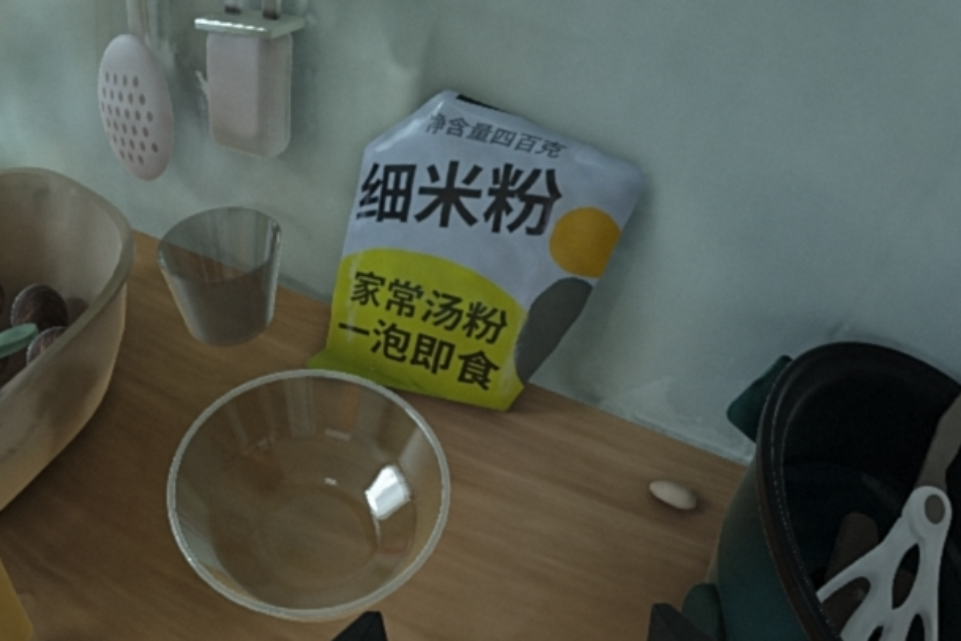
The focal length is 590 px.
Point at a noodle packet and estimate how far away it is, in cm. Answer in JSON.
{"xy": [513, 243], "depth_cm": 28.3}
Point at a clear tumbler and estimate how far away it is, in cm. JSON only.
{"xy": [220, 286], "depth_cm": 29.3}
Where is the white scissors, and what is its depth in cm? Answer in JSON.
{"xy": [931, 491], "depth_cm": 24.1}
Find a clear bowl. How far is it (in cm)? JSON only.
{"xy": [281, 520], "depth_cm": 26.9}
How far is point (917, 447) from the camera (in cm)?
29.1
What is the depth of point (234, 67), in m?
0.242
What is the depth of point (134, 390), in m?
0.298
